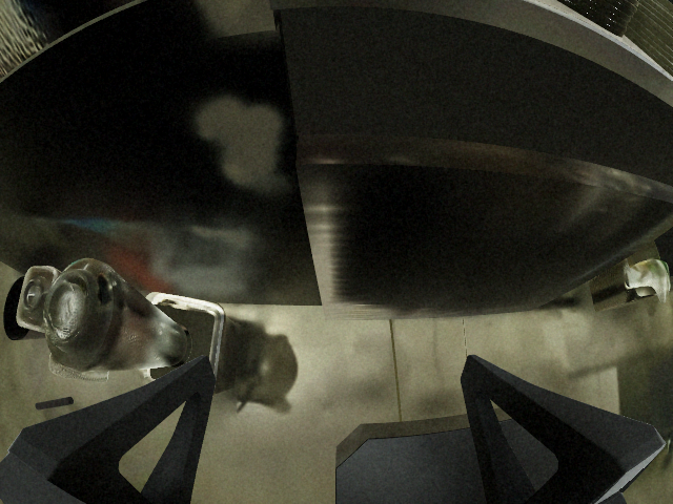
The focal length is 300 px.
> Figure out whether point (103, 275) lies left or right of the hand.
left
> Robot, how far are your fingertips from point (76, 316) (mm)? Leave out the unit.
422
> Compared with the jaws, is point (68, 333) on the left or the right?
left
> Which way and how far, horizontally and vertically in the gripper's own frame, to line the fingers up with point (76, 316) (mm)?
369 to the left, 116 down
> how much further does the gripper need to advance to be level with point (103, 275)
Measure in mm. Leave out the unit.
236
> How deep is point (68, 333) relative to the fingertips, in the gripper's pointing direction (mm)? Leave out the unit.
156
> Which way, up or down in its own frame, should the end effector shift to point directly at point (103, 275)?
down
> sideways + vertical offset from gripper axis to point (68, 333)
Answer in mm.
392 to the left, 141 down
